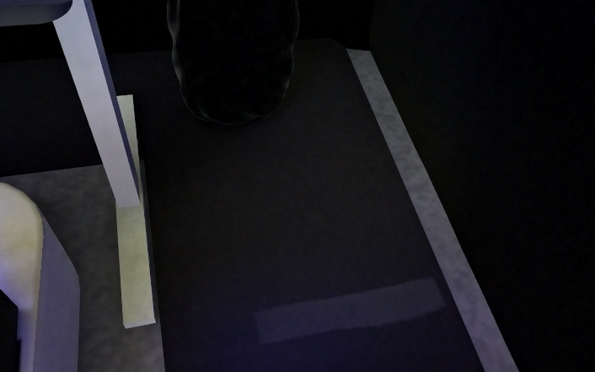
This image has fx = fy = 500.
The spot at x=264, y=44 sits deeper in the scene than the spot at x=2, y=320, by 43.5 cm.
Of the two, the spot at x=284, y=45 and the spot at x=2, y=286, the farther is the spot at x=284, y=45.
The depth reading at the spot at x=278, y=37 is 111.4 cm.
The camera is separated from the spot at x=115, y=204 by 117.0 cm.
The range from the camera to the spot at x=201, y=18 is 104.6 cm.
